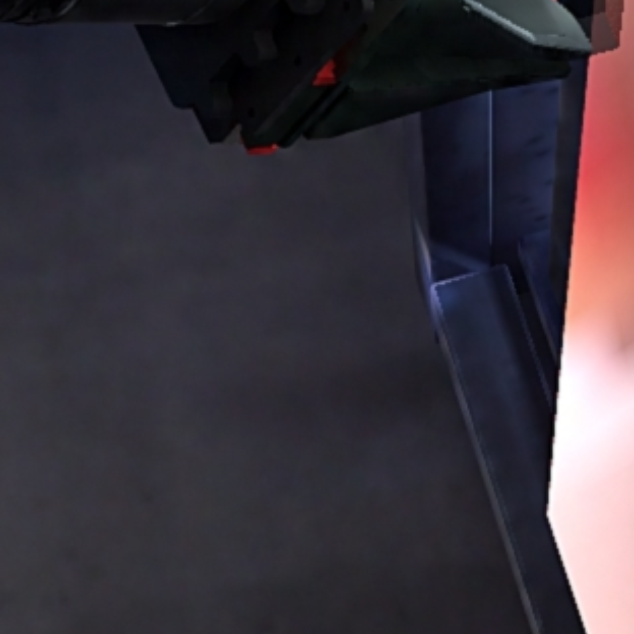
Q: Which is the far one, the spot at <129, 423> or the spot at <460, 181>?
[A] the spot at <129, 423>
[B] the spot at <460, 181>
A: [A]
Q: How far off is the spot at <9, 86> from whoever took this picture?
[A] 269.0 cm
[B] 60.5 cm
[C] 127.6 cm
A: [C]
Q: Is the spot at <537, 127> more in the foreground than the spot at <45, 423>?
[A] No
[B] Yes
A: [B]
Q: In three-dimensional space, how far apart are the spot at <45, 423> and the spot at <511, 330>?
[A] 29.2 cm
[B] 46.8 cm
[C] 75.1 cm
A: [A]
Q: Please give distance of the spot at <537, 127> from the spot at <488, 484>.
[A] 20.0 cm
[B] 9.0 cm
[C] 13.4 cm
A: [A]
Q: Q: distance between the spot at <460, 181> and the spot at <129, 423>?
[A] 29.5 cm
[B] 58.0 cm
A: [A]
